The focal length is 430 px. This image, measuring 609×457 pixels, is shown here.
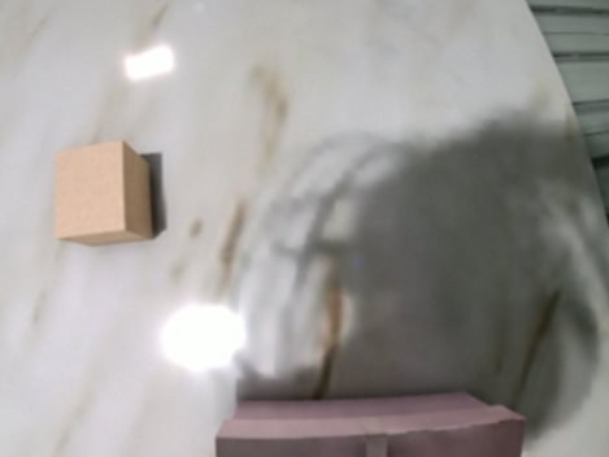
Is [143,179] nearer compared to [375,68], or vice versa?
[143,179]

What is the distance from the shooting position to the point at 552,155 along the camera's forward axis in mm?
274

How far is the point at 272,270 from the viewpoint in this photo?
253 millimetres

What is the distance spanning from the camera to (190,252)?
251 mm

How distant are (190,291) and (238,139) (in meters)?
0.097

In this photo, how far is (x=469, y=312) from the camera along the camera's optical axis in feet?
0.839

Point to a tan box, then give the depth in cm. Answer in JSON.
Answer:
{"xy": [87, 201], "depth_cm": 20.4}

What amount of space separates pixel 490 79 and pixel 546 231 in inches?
4.41

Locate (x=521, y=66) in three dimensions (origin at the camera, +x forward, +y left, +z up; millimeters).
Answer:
(282, -162, 122)

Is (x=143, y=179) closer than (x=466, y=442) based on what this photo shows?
No

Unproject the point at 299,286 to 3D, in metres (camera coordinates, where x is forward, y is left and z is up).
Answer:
(0.252, 0.003, -0.034)

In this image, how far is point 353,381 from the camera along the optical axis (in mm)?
246

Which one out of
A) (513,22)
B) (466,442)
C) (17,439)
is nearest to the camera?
(466,442)

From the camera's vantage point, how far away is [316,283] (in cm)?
25.3

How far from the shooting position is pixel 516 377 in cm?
25.2

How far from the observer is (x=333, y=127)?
0.873ft

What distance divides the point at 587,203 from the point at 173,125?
0.292 metres

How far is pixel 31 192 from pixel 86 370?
124 millimetres
